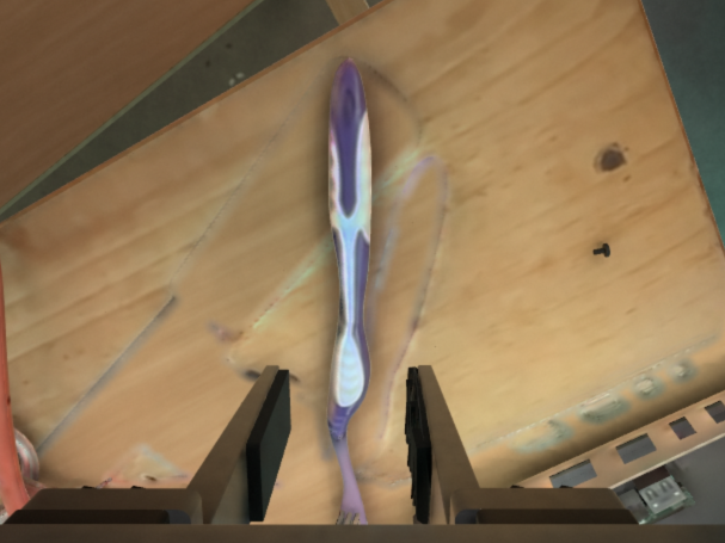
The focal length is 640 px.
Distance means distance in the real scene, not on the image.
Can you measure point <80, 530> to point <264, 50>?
~87.6cm
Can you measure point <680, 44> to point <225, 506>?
~49.2cm
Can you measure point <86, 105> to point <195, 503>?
~49.8cm
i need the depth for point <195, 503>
Roughly 9.9cm from the viewpoint.
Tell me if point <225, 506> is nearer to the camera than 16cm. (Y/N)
Y
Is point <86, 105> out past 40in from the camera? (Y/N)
N
